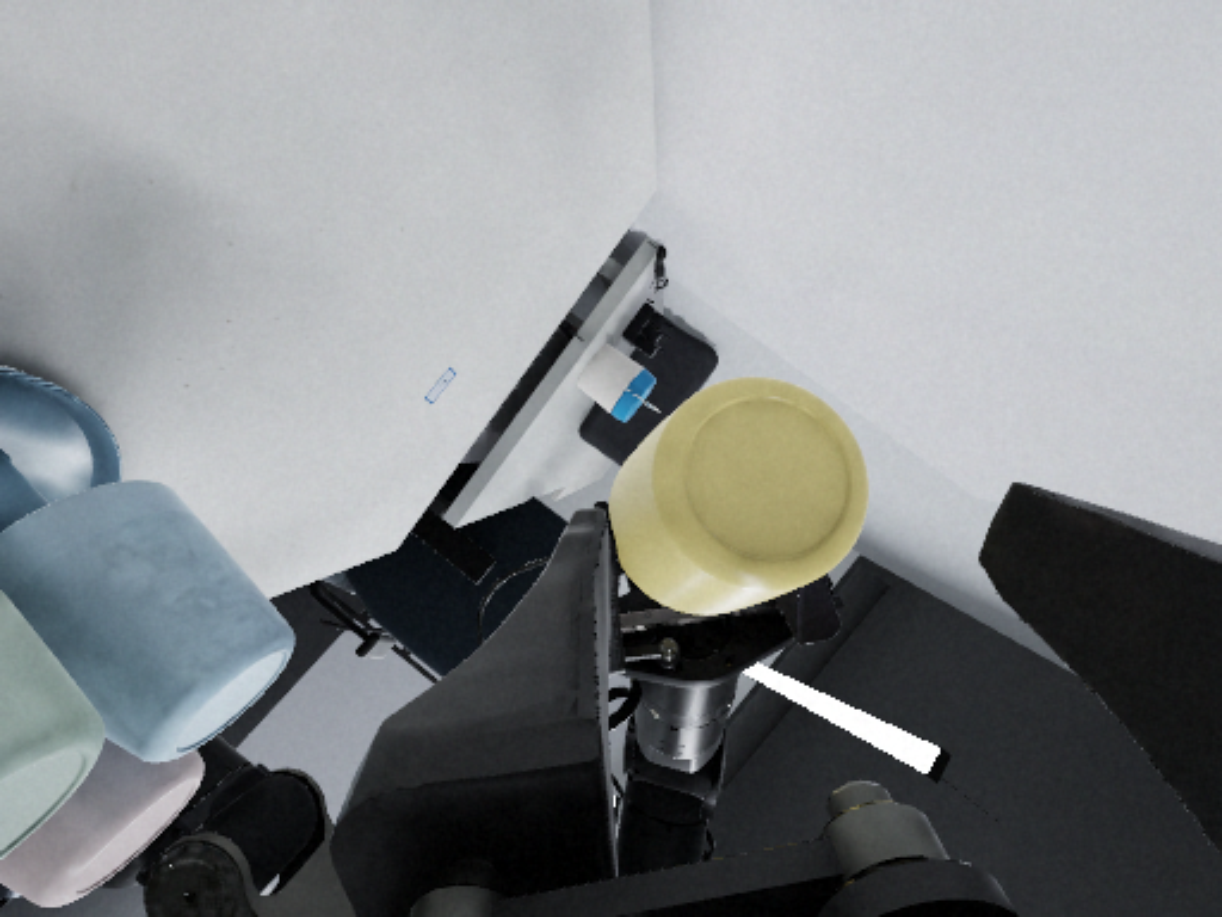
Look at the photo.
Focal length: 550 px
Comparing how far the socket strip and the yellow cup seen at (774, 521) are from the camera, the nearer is the yellow cup.
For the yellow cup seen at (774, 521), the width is 56 mm.
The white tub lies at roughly 969 mm from the camera.
